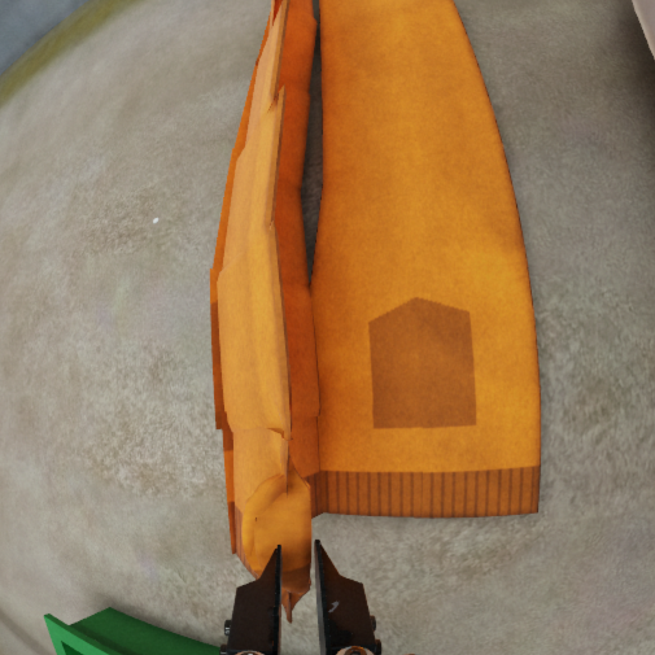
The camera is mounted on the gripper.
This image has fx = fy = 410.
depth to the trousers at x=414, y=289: 252 mm
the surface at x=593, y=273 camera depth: 216 mm
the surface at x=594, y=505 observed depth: 206 mm
